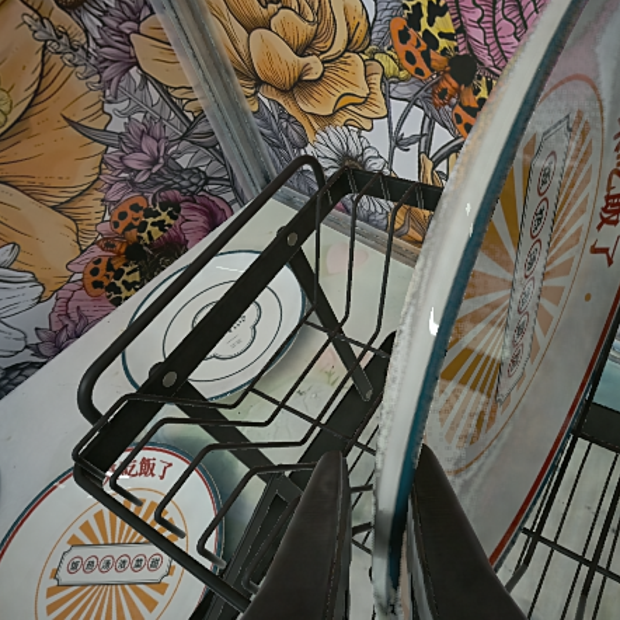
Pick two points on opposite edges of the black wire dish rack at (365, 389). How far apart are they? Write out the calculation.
Actual size ~ 20.8 cm
Edges: (133, 529), (423, 183)
Apparent size = sqrt((423 - 133)**2 + (529 - 183)**2) = 451 px
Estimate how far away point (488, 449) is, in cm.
19.5
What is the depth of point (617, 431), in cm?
38.7
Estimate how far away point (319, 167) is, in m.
0.29
